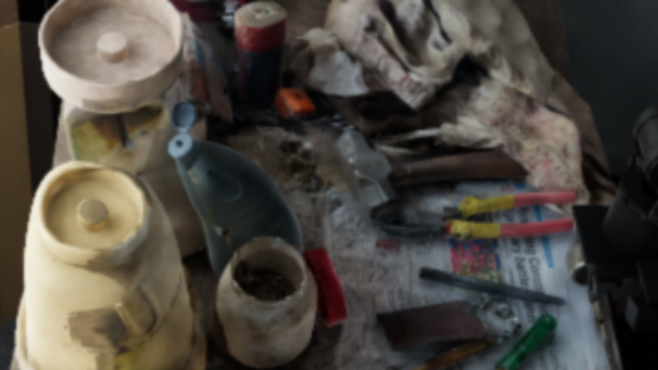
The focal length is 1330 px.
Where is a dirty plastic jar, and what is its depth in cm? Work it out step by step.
Pixel: (248, 321)
Edge pixels: (249, 366), (280, 239)
Size in pixels = √((280 − 249)² + (366 − 239)²) = 131 px
Actual size ≈ 12.3 cm
Depth = focal length × actual size / size in pixels = 1330 × 12.3 / 131 = 124.9 cm
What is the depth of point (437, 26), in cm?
146.7
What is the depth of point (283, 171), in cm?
140.3
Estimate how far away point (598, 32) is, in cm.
205.6
